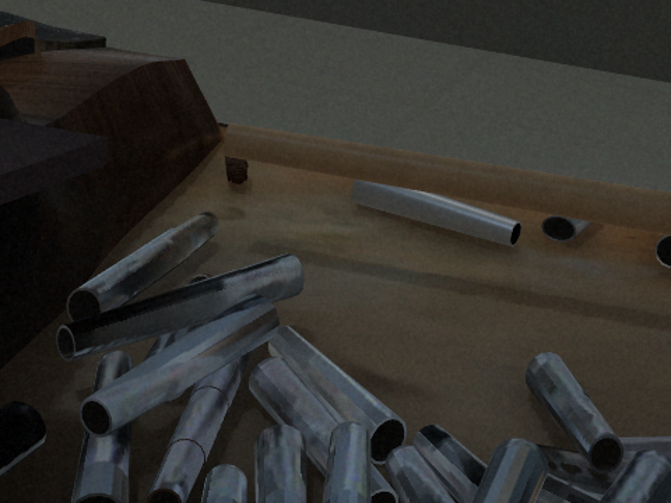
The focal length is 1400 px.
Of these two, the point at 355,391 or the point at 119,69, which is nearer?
the point at 355,391

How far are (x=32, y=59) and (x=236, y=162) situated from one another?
5.5 centimetres

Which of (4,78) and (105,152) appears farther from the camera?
(4,78)

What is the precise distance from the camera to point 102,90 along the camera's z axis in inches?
12.02

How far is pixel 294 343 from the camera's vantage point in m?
0.248

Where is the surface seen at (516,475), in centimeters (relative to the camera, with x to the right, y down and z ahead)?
(2.5, 3.1, 19.3)

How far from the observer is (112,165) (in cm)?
29.5

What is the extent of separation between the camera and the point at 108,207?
11.23 inches

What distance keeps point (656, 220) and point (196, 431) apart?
0.110 metres

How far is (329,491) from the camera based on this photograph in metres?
0.194

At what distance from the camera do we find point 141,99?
0.324m

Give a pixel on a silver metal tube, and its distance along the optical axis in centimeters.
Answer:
(80, 301), 25.9 centimeters

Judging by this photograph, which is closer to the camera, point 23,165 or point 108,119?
point 23,165

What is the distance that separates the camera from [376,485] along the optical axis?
204mm

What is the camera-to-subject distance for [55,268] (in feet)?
0.822

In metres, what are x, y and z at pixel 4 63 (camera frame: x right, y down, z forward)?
(-0.077, -0.044, 0.326)

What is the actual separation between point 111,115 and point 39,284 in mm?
70

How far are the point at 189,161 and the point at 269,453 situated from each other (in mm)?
149
